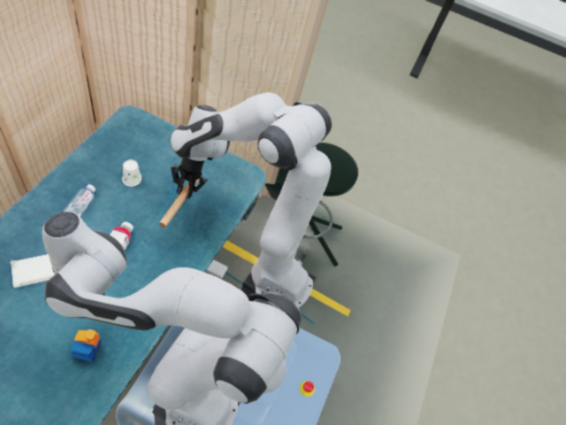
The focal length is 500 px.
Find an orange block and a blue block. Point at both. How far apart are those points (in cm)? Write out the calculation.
Orange block: at (84, 337), depth ≈ 146.6 cm
Blue block: at (81, 351), depth ≈ 145.7 cm
Gap in the image plane ≈ 3.9 cm
Depth gap = 146.6 − 145.7 = 0.9 cm
Distance = √(gap in the image plane² + depth gap²) = √(3.9² + 0.9²) = 4.0 cm
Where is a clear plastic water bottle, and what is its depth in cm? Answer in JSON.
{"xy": [87, 193], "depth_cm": 178.5}
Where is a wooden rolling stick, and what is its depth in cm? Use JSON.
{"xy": [178, 204], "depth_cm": 172.2}
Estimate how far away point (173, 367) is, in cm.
112.5
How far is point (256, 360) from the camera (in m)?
0.886
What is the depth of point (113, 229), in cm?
171.6
